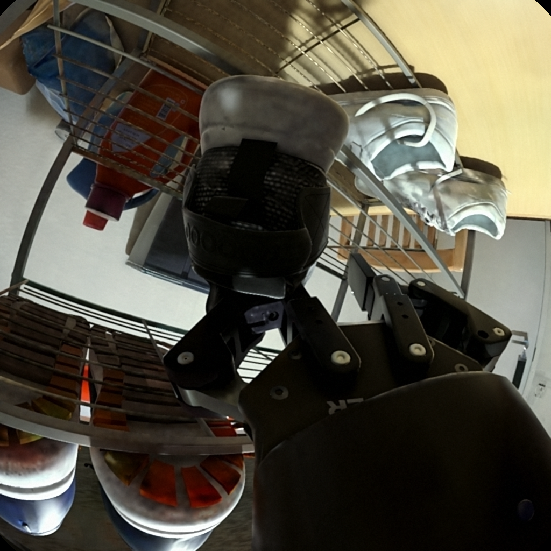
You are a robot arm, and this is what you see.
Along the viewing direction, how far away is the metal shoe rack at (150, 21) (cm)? 7.3 centimetres
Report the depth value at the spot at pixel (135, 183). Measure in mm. 380 millimetres
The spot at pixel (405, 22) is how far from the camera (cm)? 16.6 centimetres
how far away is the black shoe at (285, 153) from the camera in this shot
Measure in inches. 3.7 inches
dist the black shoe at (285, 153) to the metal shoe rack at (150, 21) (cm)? 10.2 centimetres
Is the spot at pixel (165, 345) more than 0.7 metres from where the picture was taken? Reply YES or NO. NO
